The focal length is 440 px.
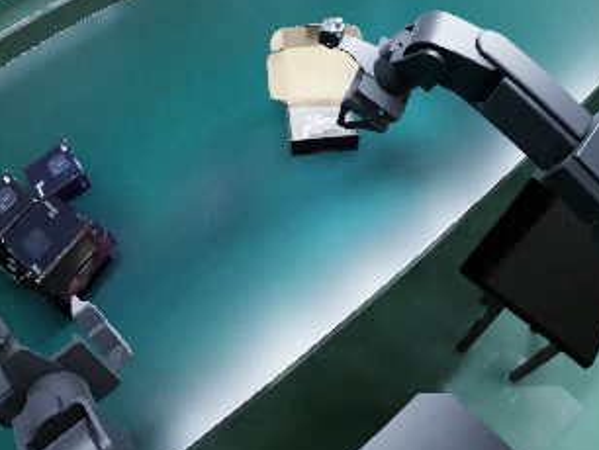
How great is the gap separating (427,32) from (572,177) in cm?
20.9

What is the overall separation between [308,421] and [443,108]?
96.4 cm

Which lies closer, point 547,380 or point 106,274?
point 106,274

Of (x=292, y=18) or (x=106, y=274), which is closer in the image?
(x=106, y=274)

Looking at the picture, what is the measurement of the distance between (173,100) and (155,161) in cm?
15.4

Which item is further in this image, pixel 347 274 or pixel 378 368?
pixel 378 368

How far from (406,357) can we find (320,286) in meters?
0.90

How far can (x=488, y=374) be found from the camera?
126.7 centimetres

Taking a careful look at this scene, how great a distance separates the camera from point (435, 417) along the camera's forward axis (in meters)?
0.99

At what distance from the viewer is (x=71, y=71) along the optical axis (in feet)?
2.88

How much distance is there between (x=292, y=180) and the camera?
65.5cm

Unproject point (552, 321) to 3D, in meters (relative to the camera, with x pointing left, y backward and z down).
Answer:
(-0.547, -0.825, 0.209)

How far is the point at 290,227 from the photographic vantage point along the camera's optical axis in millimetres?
608

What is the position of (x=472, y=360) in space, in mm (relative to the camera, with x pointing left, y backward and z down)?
(-557, -1298, 441)

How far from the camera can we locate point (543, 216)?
0.98 metres

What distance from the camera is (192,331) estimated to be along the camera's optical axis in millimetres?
527

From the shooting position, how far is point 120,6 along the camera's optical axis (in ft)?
3.43
